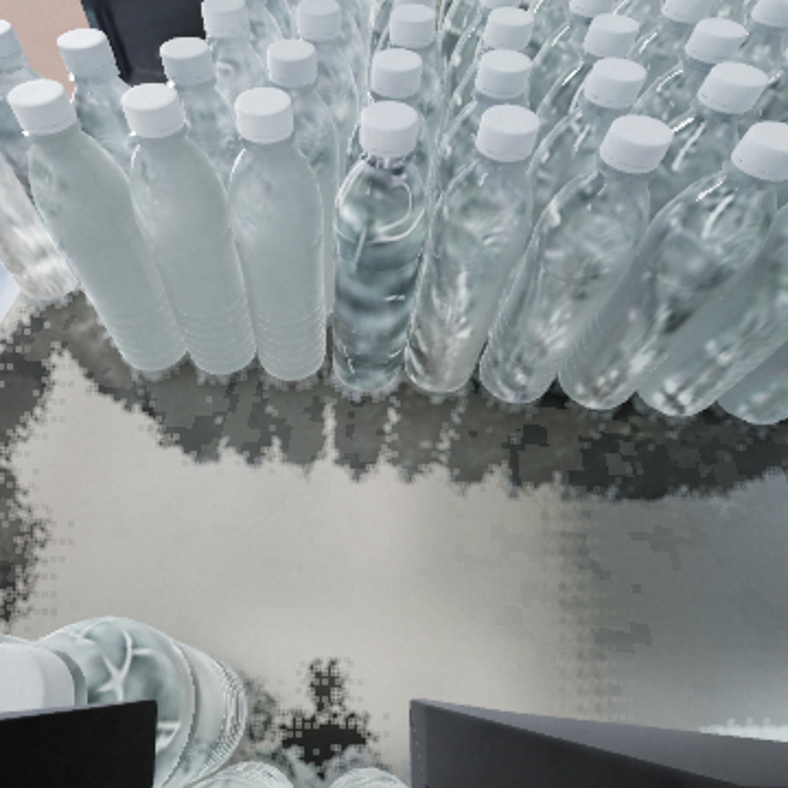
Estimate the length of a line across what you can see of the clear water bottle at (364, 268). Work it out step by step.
Real size ≈ 5.3 cm
Opposite edges: (333, 268), (420, 268)
Size in the image = 420 − 333 = 87 px
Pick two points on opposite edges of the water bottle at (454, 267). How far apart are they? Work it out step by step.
Real size ≈ 5.4 cm
Opposite edges: (425, 260), (509, 281)
Size in the image = √((509 − 425)² + (281 − 260)²) = 87 px
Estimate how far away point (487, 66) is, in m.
0.272
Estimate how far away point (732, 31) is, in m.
0.296
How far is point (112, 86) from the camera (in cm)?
30.1
